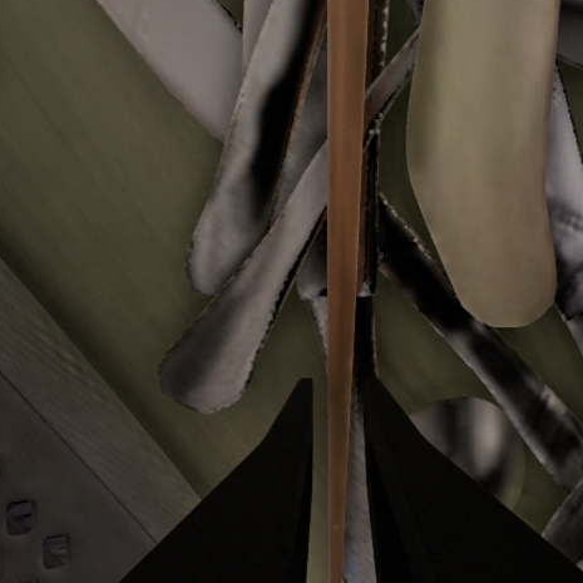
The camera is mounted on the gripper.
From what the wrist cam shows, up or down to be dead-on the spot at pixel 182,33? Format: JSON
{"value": "up"}

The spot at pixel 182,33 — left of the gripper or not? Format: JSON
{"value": true}

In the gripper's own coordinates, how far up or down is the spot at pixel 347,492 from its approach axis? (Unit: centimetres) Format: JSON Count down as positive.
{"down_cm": 4.6}

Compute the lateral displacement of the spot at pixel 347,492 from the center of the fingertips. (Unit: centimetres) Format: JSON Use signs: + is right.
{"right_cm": 0.4}

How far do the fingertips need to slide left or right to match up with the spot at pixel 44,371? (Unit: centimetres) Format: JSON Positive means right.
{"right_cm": -7.5}

